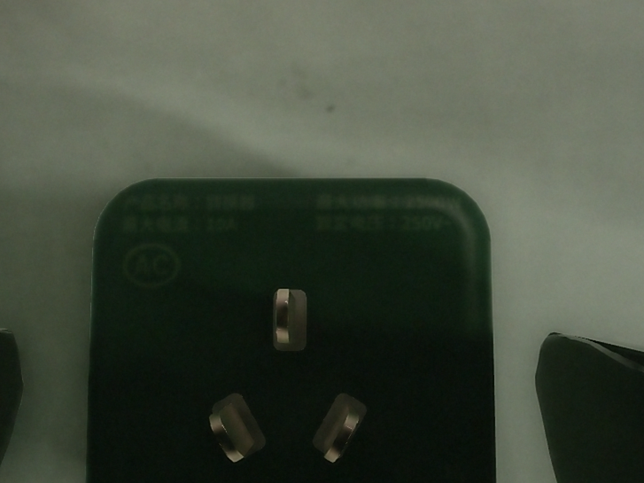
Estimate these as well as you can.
Question: Out of the point at (479, 269) and the point at (62, 21), which is closer in?
Answer: point at (479, 269)

Question: Please report how much more distance separates the camera from the point at (503, 478) than from the point at (321, 251). Report lengths in meters.
Answer: 0.053

Question: Not the pixel distance, the real one: how far is the point at (321, 251) from the point at (479, 269), in meters?
Answer: 0.022

Question: how far is the point at (237, 23) from the point at (503, 478) in real life
Report lengths in meters.
Answer: 0.108

Question: What's nearer the camera in this picture, the point at (89, 217) or the point at (474, 206)?
Answer: point at (474, 206)

Question: What is the true 3D distance from the point at (62, 21) to the point at (89, 217), in meters?
Answer: 0.042

Question: Depth of the point at (237, 23) from the viewer, in meters?
Answer: 0.189

